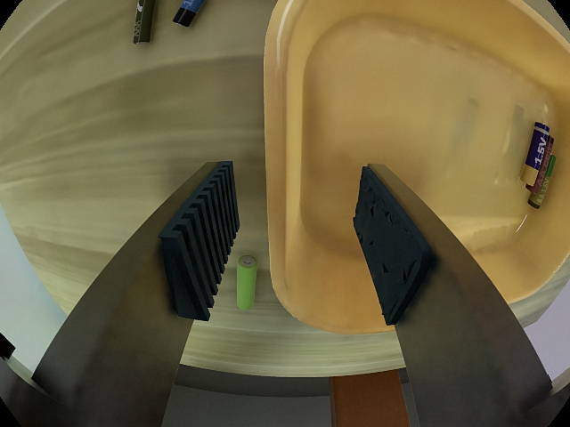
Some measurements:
The small dark battery at (145,27) is at a depth of 3.2 inches.
The range from the camera to the dark red battery at (541,172) is 4.0 inches.
Looking through the camera, the light green battery at (249,275) is about 6.2 inches away.
The spot at (330,88) has a depth from the camera of 4.1 inches.
